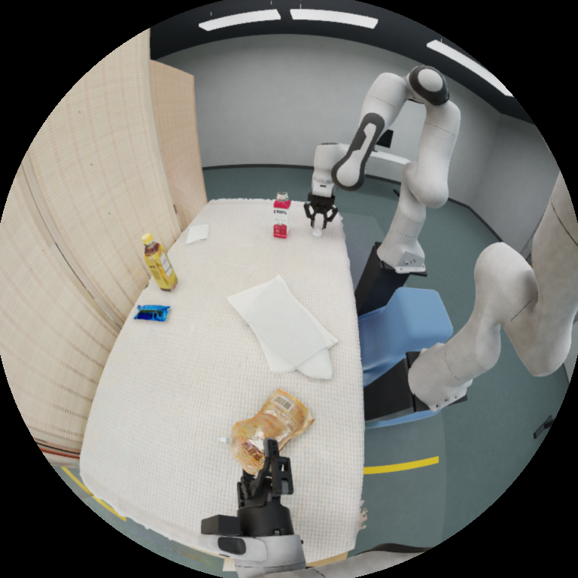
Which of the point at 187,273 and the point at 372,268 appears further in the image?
the point at 372,268

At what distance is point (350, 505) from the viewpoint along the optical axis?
239mm

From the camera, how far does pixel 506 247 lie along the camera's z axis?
0.19 m

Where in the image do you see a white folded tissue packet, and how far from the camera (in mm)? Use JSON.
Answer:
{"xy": [202, 230], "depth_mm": 814}

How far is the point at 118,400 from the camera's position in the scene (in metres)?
0.35

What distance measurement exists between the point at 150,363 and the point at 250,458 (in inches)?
14.09

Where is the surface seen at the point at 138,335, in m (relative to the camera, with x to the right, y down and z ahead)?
(-0.447, 0.137, 0.480)

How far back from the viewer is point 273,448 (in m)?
0.24

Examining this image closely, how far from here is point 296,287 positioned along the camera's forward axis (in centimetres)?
62.9

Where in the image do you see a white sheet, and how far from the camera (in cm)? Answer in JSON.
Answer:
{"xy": [289, 330], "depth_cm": 48.3}

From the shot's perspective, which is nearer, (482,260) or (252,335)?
(482,260)

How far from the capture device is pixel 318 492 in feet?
0.87

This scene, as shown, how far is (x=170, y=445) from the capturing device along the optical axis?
307 mm

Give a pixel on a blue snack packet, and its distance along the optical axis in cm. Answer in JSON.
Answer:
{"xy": [150, 312], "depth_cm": 50.2}

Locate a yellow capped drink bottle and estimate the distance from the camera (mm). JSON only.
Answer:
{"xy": [162, 275], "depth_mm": 528}

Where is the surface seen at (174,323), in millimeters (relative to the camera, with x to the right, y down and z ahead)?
(-328, 99, 520)

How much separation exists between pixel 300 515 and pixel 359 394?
12.50 inches

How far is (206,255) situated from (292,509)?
2.650 ft

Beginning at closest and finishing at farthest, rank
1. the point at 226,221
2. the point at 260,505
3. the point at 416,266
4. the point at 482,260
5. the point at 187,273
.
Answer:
1. the point at 260,505
2. the point at 482,260
3. the point at 187,273
4. the point at 416,266
5. the point at 226,221

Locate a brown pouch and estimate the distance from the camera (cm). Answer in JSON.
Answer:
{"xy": [275, 411], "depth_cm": 35.6}

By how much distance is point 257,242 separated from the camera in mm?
770

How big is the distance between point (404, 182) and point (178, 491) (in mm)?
1057
